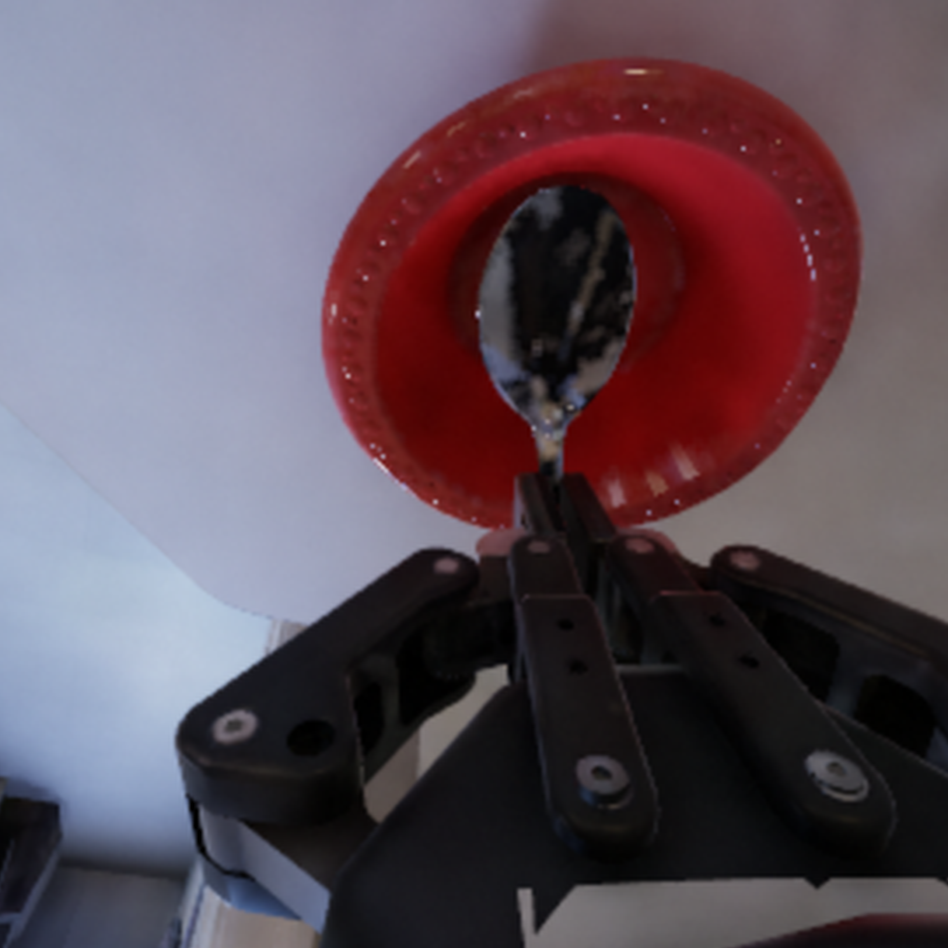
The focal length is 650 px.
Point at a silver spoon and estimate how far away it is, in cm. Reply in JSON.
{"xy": [557, 250], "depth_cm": 14.6}
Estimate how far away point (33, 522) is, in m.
1.31
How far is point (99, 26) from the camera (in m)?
0.17
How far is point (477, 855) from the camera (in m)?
0.07
